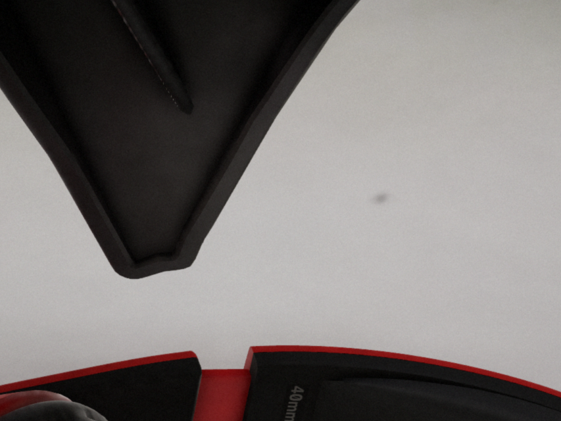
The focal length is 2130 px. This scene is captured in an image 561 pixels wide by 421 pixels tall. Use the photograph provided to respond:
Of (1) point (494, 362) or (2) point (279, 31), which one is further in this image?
(1) point (494, 362)

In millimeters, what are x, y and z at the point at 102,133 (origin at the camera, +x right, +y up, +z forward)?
(-29, 13, 348)

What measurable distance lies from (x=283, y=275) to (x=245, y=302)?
0.014 m

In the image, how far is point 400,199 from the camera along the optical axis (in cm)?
54.3

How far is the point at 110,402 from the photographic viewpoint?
1.346 ft

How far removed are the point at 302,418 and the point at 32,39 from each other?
123mm

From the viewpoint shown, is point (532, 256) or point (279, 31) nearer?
point (279, 31)

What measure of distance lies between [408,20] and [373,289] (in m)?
0.125

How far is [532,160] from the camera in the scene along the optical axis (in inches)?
21.98

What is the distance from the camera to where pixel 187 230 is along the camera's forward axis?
35.9 centimetres

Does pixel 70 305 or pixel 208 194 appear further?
pixel 70 305

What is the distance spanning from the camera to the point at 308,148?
561 millimetres

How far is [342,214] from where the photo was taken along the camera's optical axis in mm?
538

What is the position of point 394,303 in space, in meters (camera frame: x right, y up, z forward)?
(0.027, -0.022, 0.509)

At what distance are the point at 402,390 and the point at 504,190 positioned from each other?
5.37 inches

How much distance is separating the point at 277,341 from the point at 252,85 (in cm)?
16.3

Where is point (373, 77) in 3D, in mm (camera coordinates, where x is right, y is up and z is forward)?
(26, 37, 589)

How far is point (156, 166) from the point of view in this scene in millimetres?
352

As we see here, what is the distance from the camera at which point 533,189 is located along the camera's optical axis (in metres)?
0.548

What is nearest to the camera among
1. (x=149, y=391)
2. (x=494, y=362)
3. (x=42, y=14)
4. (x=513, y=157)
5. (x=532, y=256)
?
(x=42, y=14)

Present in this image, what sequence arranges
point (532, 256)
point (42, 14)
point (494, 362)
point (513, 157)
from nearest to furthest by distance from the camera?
1. point (42, 14)
2. point (494, 362)
3. point (532, 256)
4. point (513, 157)

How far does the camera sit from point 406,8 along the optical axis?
0.619 meters
